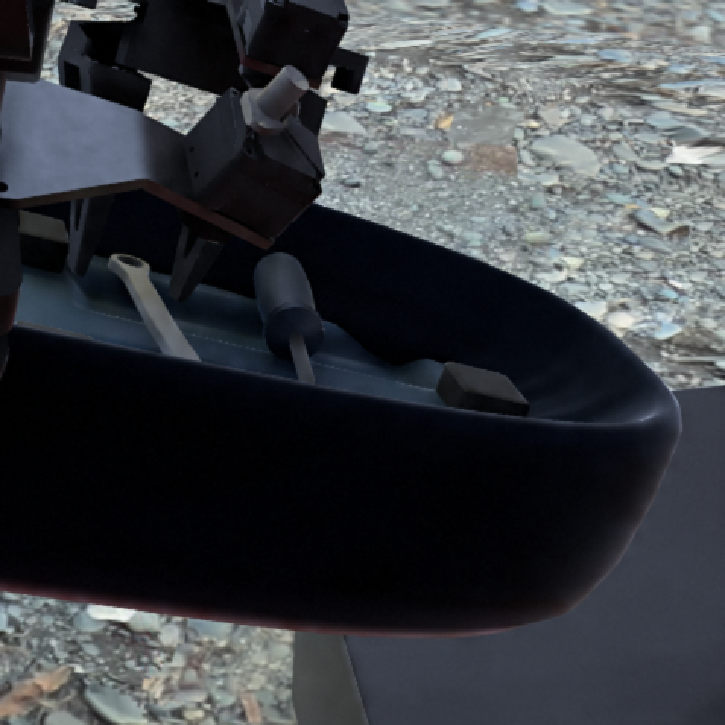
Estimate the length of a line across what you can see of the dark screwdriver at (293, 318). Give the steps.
Actual size ≈ 2.0 cm
Edges: (263, 324), (318, 314)
Size in the image = √((318 − 263)² + (324 − 314)²) = 56 px
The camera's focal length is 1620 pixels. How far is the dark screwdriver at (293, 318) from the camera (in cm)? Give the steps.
Distance = focal length × actual size / size in the image = 1620 × 2.0 / 56 = 57.9 cm
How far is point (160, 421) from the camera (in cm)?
43.5
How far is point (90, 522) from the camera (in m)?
0.444
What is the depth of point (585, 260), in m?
1.705
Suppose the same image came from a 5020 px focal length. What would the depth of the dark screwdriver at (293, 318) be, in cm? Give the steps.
Distance = focal length × actual size / size in the image = 5020 × 2.0 / 56 = 179.3 cm
